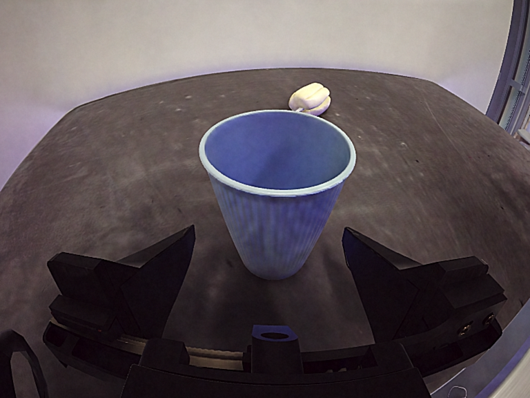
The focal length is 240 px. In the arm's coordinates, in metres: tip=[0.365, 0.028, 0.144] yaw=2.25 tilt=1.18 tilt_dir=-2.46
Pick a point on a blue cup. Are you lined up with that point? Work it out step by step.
Blue cup: at (304, 154)
Spot straight below the gripper: (268, 272)
Offset right in the image: about 0.026 m
Offset up in the image: about 0.056 m
Image right, in the arm's axes = (cos(yaw), sin(yaw)) = (cos(2.25), sin(2.25)) = (-0.628, 0.778)
Image up, in the arm's axes = (-sin(yaw), cos(yaw)) = (-0.778, -0.628)
Move = offset right * image right + offset up * image up = 0.026 * (-0.628, 0.778) + 0.056 * (-0.778, -0.628) = (-0.060, -0.015) m
New position = tip + move = (0.365, 0.028) + (-0.060, -0.015) = (0.305, 0.013) m
Length of the move = sqrt((-0.060)^2 + (-0.015)^2) = 0.062 m
Lined up (within 0.02 m)? 0.062 >= 0.02, so no
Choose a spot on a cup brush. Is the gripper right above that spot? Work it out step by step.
Cup brush: at (303, 103)
Spot straight below the gripper: (268, 272)
Offset right in the image: about 0.060 m
Offset up in the image: about 0.268 m
Image right, in the arm's axes = (cos(yaw), sin(yaw)) = (cos(2.25), sin(2.25)) = (-0.628, 0.778)
Image up, in the arm's axes = (-sin(yaw), cos(yaw)) = (-0.778, -0.628)
Move = offset right * image right + offset up * image up = 0.060 * (-0.628, 0.778) + 0.268 * (-0.778, -0.628) = (-0.246, -0.122) m
New position = tip + move = (0.365, 0.028) + (-0.246, -0.122) = (0.119, -0.094) m
Length of the move = sqrt((-0.246)^2 + (-0.122)^2) = 0.275 m
Lined up (within 0.02 m)? 0.275 >= 0.02, so no
